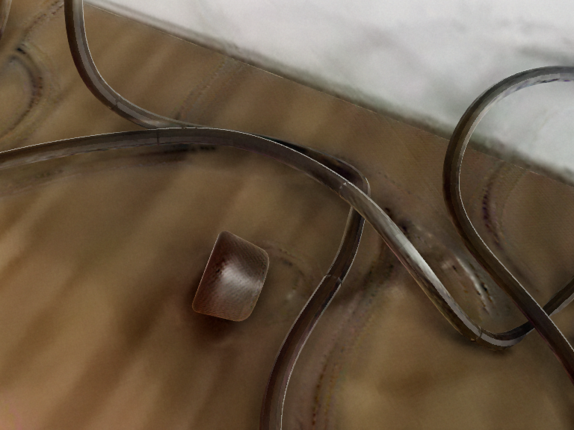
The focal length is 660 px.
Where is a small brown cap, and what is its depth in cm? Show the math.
Position in the image: (225, 269)
Opposite edges: (218, 317), (247, 241)
Size in pixels = sqrt((247 - 218)^2 + (317 - 241)^2) = 81 px
Real size: about 2.3 cm
Depth = focal length * real size / size in pixels = 660 * 2.3 / 81 = 18.7 cm
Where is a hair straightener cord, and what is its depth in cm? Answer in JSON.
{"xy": [344, 173], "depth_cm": 23.1}
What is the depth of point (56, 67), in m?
0.253
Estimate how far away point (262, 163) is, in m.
0.240
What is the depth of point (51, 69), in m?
0.252
